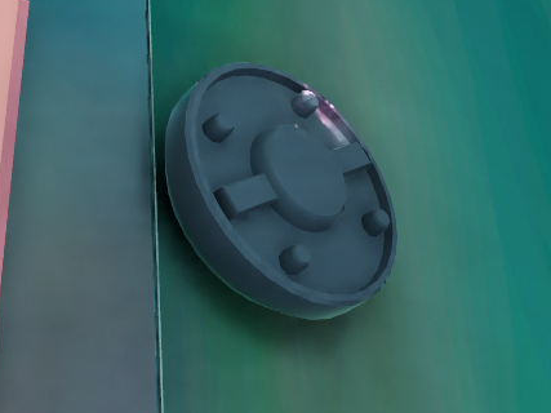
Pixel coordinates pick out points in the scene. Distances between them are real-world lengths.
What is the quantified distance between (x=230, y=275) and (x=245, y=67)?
0.059 m

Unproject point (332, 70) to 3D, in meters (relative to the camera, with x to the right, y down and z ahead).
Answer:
(0.018, -0.044, 0.328)

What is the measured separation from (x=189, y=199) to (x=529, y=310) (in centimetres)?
15.3

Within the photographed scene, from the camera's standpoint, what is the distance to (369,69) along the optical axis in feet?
1.129

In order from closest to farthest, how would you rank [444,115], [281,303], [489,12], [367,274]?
[281,303], [367,274], [444,115], [489,12]

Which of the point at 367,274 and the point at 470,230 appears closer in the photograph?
the point at 367,274

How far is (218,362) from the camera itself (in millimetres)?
234

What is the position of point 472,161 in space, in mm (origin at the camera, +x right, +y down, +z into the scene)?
(69, -16, 360)

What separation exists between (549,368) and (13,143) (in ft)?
0.630

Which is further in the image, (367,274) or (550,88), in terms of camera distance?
(550,88)

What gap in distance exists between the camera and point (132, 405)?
0.695 feet

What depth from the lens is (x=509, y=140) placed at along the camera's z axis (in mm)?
386

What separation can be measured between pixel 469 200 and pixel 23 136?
0.171m

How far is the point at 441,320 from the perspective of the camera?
301 mm

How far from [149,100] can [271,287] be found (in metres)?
0.066

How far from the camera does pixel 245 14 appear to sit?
31.1cm

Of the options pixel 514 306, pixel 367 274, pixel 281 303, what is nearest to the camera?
pixel 281 303

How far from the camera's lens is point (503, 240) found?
34.8 centimetres

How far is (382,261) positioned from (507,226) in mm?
106

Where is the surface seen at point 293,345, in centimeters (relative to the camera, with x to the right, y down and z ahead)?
(0.5, 3.5, 25.4)

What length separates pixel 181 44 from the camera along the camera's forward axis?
0.282 m

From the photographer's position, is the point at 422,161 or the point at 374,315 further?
the point at 422,161

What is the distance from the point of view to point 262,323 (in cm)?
25.0
